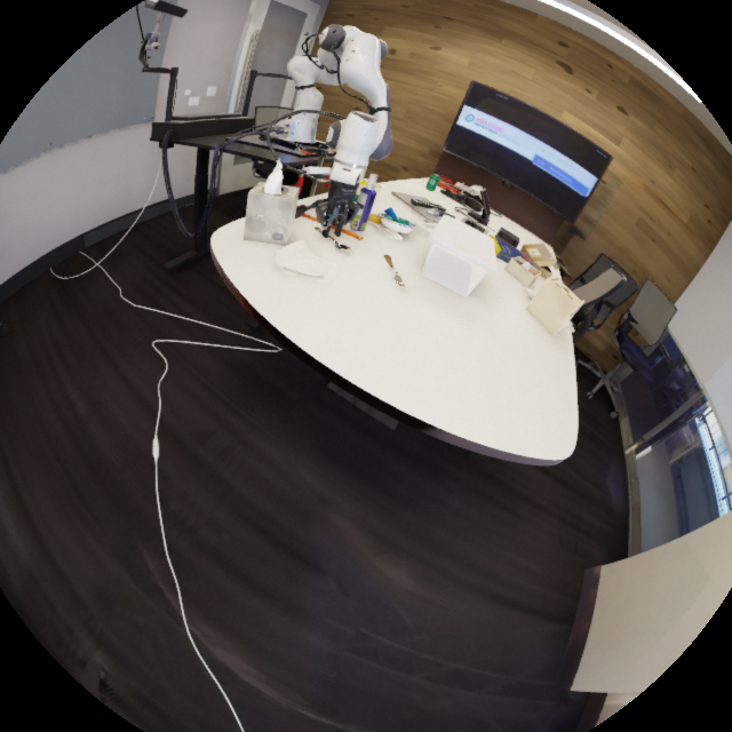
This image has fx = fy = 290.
What's the depth to the chair at 607,278 in mm?
Around 1313 mm.

So how far away from us is the beige box at 559,307 in this picture in mm?
Around 786 mm.

Could you estimate how much farther the small cream box at 520,273 is from the camera than the white plastic box at 447,261 in mm?
Around 301 mm.

What's the z-distance of the grey tissue box at 277,217 from the camera in mm?
Around 632 mm.

